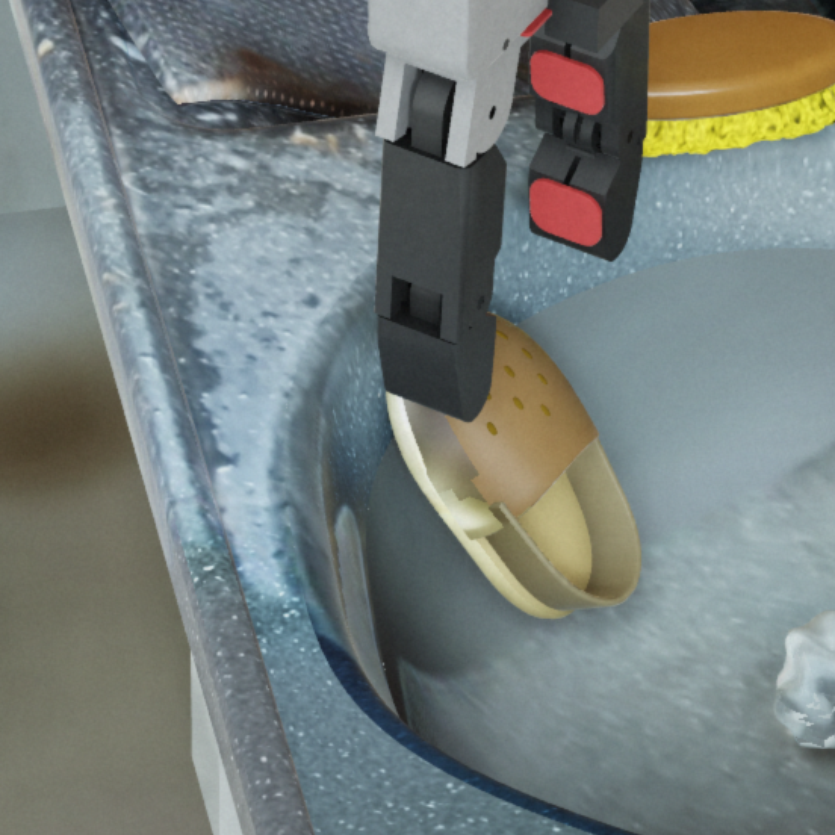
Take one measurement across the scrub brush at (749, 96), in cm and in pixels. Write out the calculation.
True size ≈ 6.2 cm
Edges: (744, 10), (752, 143)
Size in the image = √((752 − 744)² + (143 − 10)²) = 133 px
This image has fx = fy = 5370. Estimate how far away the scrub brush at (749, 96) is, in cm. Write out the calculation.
Depth = focal length × true size ÷ size in the image = 5370 × 6.2 ÷ 133 = 250.3 cm
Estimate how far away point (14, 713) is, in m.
3.372
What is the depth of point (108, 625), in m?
3.438
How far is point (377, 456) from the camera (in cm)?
231.3
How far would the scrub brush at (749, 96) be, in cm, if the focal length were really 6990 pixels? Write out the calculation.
Depth = focal length × true size ÷ size in the image = 6990 × 6.2 ÷ 133 = 325.8 cm
